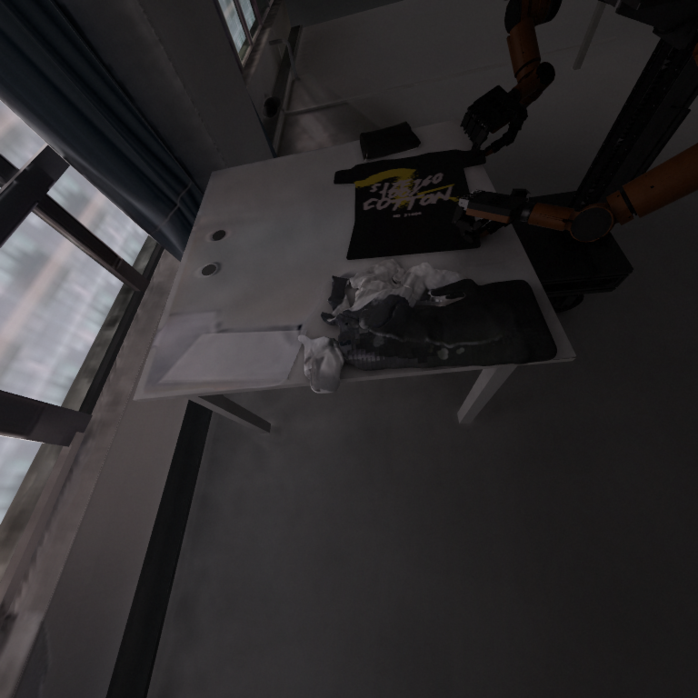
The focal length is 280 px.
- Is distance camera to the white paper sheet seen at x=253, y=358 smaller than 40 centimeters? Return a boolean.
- False
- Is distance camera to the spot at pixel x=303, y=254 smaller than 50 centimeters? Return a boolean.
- False
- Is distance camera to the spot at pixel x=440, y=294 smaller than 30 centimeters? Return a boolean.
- False
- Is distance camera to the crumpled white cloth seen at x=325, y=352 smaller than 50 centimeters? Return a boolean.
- False
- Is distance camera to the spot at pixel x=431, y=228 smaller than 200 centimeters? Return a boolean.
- True
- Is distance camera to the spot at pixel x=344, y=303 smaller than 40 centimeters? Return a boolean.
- False
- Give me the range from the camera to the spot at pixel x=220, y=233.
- 116.4 centimeters
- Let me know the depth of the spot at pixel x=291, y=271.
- 98.2 centimeters
